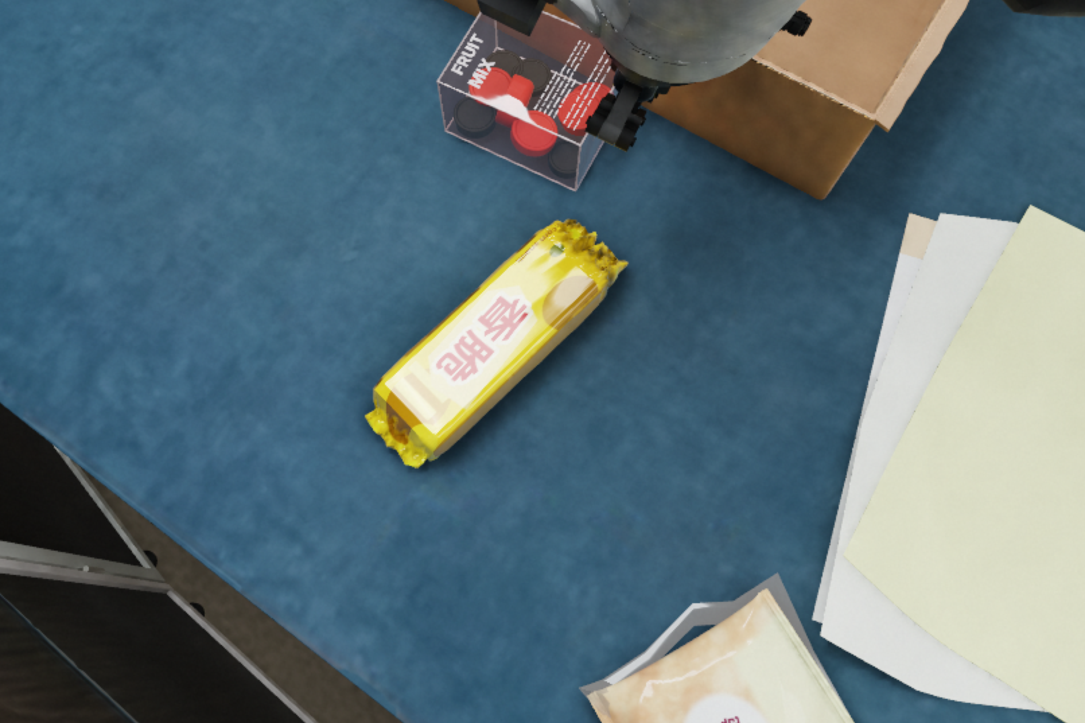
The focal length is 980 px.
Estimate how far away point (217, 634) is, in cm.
127.8
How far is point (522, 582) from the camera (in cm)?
62.5
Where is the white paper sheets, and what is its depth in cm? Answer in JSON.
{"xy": [913, 330], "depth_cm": 65.2}
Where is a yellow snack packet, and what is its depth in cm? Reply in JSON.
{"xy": [439, 380], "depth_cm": 63.0}
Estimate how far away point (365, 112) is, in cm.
74.5
